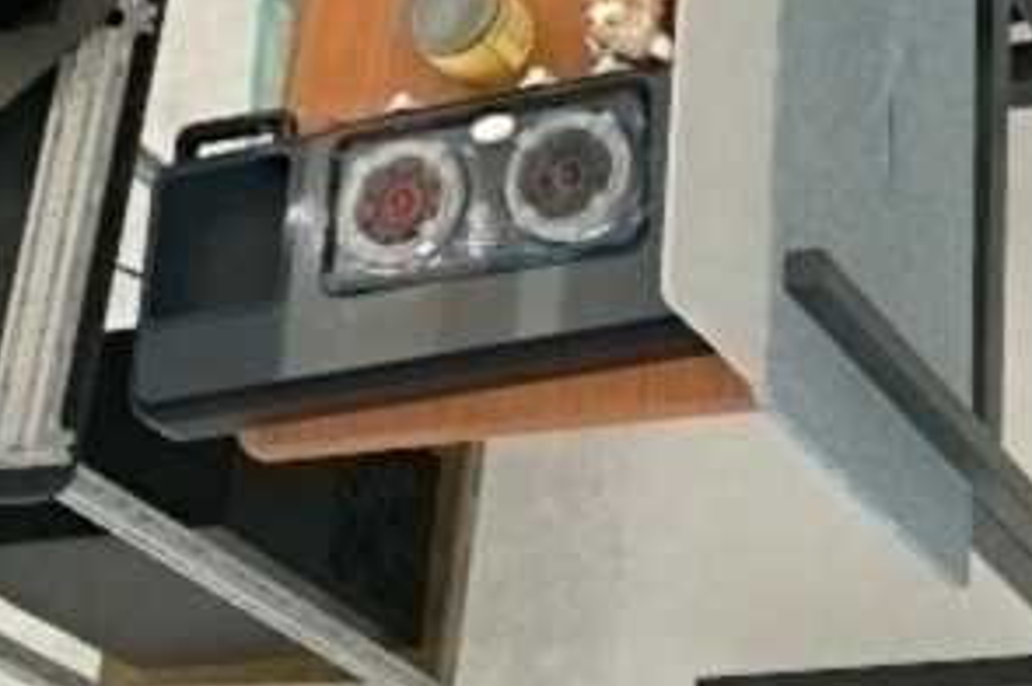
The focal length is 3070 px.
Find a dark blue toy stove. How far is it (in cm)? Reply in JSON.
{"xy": [414, 267], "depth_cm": 182.6}
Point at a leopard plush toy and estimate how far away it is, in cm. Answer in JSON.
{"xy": [641, 8], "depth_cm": 186.8}
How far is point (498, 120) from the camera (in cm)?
184.6
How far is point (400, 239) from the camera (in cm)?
183.7
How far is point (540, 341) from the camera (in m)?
1.768
